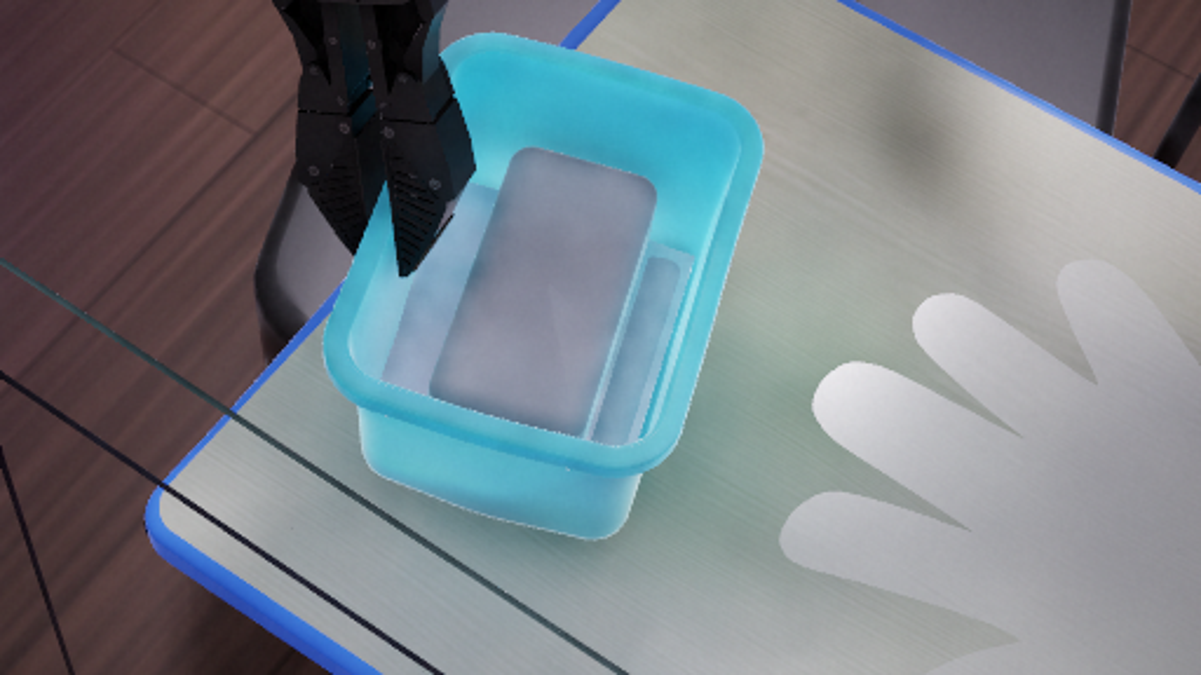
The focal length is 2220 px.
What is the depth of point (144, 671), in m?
1.715
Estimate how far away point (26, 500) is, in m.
1.788
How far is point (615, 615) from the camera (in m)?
0.976
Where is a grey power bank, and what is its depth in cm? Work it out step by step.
Pixel: (582, 263)
Edge pixels: (471, 266), (625, 314)
Size in the image = √((625 - 471)² + (314 - 266)²) = 161 px
Real size ≈ 7.0 cm
Distance from the camera = focal length × real size / size in the image = 2220 × 7.0 / 161 = 96.5 cm
